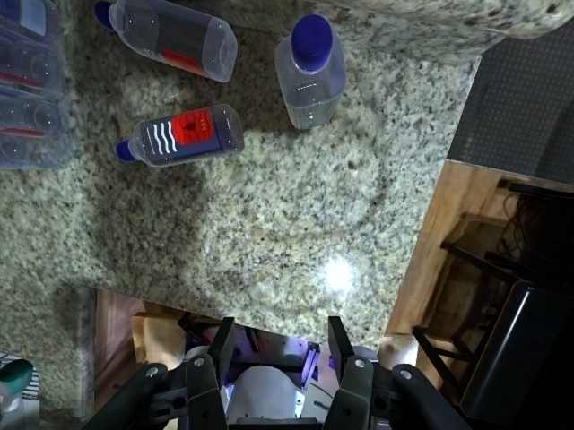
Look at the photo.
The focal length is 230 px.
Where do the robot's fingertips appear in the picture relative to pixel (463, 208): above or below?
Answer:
Below
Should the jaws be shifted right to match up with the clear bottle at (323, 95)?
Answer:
Yes
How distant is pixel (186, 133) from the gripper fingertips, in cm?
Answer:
26.0 cm
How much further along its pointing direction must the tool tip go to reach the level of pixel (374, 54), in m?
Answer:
0.195 m
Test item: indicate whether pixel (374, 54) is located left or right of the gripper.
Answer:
Right
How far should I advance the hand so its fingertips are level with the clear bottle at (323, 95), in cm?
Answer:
7.2 cm
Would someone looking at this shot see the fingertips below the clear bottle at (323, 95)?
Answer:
Yes
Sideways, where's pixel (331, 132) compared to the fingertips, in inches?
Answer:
Right: 2.7 in
